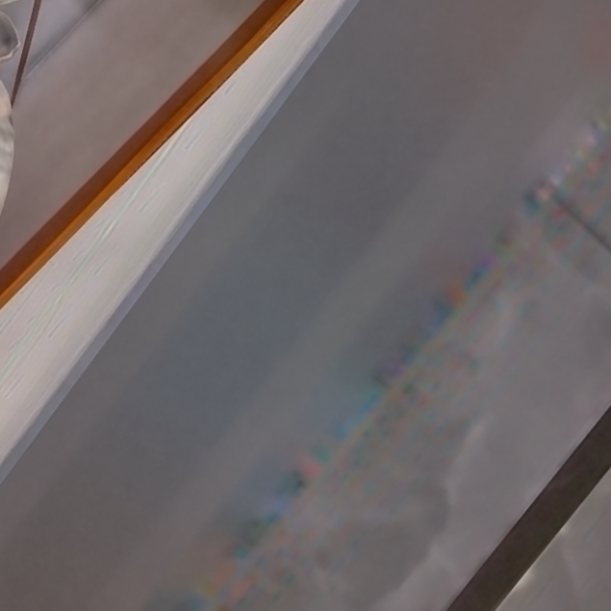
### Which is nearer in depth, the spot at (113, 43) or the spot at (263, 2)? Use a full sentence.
The spot at (113, 43) and the spot at (263, 2) differ in depth, and the closer of them is the spot at (263, 2).

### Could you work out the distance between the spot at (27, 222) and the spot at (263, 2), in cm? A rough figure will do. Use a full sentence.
Between the spot at (27, 222) and the spot at (263, 2), the distance is 7cm.

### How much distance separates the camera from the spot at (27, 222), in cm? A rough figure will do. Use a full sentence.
The distance from the camera to the spot at (27, 222) is 24cm.

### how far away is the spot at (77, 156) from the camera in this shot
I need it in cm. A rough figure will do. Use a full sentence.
From the viewpoint of this photo, the spot at (77, 156) is 24cm away.

